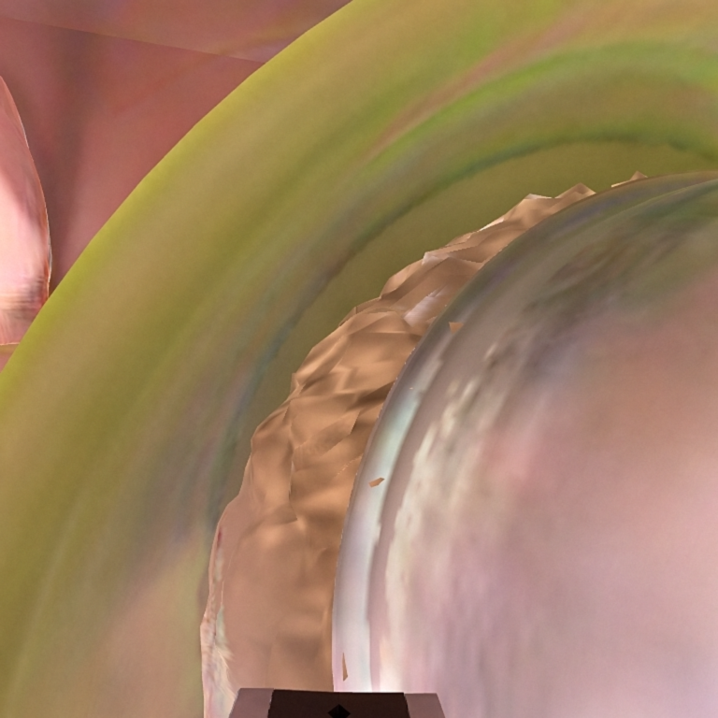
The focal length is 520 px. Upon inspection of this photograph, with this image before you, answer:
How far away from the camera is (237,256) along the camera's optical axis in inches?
3.14

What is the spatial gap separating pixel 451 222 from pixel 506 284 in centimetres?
4.1

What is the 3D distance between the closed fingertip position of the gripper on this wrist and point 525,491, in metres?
0.05

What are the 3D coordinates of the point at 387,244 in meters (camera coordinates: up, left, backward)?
(0.033, -0.008, -0.151)

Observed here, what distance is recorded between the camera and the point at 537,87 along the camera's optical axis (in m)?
0.12

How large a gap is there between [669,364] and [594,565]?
0.03 meters

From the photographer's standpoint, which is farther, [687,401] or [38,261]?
[38,261]

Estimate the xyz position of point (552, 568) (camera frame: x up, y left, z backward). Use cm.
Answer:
(-3.1, -2.8, -7.6)

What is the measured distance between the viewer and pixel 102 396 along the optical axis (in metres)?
0.07

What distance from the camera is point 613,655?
0.228ft

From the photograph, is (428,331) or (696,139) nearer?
(428,331)

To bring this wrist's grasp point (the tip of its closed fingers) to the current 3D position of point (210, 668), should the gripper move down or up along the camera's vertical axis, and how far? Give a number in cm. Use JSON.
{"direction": "down", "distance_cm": 2.0}

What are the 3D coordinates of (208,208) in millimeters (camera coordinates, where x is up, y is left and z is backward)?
(21, 22, -75)

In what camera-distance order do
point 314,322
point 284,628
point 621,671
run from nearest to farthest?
point 621,671
point 284,628
point 314,322

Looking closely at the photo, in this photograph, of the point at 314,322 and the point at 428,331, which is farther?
the point at 314,322

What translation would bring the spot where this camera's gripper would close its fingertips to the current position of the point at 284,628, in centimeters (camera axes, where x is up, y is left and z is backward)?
(-0.4, 1.3, -4.0)

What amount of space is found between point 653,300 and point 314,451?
0.08m

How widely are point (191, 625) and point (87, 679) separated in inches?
1.87

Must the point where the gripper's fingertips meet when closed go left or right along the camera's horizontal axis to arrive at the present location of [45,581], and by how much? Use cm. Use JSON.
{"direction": "left", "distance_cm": 4.0}

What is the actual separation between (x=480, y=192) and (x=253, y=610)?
0.13m

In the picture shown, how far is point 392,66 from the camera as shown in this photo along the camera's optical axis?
0.08 m

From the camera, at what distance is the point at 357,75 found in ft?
0.26

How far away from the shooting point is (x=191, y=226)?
2.92 inches

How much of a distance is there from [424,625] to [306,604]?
3.7 cm

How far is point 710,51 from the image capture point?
0.12 meters

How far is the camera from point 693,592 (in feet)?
0.22

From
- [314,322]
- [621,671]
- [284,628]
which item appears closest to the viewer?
[621,671]
